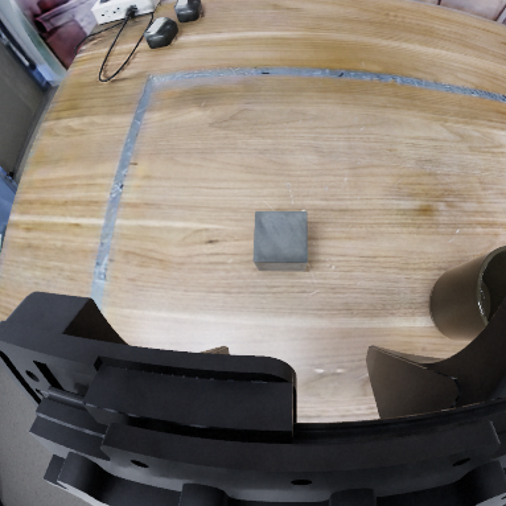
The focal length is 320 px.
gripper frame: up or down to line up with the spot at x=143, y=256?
down
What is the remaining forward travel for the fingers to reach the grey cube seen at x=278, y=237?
15.9 cm
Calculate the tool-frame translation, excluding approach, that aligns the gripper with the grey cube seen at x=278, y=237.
left by 1.9 cm, down by 1.9 cm
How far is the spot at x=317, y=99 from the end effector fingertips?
36.1 cm
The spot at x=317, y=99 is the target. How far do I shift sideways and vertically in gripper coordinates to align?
right by 2.8 cm, up by 9.5 cm
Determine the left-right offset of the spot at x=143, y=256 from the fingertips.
left by 18.3 cm
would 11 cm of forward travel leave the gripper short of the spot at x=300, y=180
yes
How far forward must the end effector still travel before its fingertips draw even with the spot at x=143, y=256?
18.6 cm
